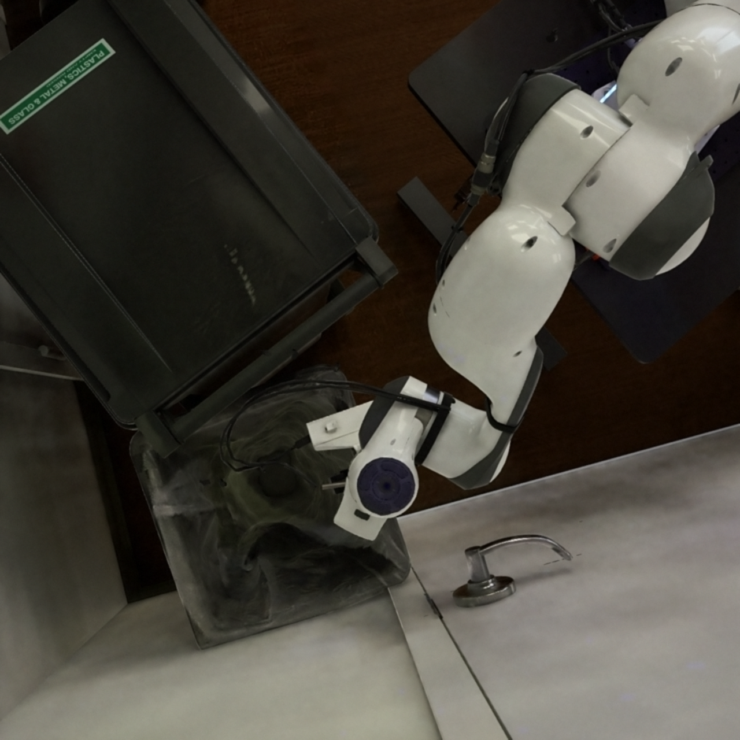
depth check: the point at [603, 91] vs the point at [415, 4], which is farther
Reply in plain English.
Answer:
The point at [415, 4] is farther.
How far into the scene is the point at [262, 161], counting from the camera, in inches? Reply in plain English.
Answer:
40.7 inches from the camera.
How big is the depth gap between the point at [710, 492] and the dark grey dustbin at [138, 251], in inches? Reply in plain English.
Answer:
11.2 inches.
